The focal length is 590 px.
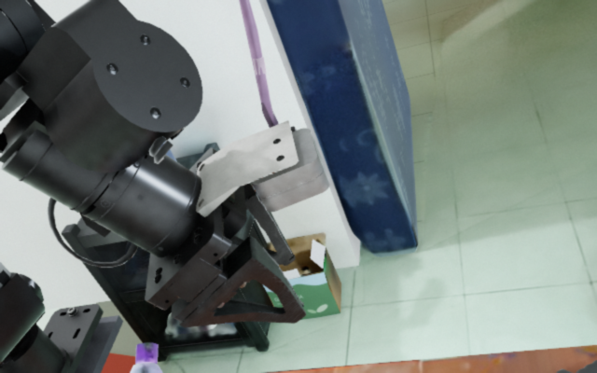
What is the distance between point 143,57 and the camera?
0.273 meters

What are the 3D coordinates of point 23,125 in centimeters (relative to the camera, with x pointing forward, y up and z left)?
(31.7, 3.3, 14.8)

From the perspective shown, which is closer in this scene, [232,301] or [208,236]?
[208,236]

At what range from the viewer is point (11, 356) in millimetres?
609

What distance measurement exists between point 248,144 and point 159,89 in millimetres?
102

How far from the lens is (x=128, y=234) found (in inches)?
13.70

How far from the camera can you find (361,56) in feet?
4.910

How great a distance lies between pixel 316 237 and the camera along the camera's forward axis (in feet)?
5.706

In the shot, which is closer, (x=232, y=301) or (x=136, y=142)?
(x=136, y=142)

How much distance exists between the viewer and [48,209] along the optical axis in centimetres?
36.9

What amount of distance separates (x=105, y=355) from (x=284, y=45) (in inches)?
35.67

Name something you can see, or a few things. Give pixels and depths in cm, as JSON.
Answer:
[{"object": "dark blue mat", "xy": [317, 33], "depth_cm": 137.5}]

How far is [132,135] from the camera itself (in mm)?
267

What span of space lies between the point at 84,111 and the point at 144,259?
1404 millimetres

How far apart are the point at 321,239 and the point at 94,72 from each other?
149.5 cm

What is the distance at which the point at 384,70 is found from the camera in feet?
6.126

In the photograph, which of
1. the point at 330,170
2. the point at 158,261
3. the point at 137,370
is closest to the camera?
the point at 158,261

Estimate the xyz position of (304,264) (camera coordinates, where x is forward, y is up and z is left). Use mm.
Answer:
(1739, -230, -18)
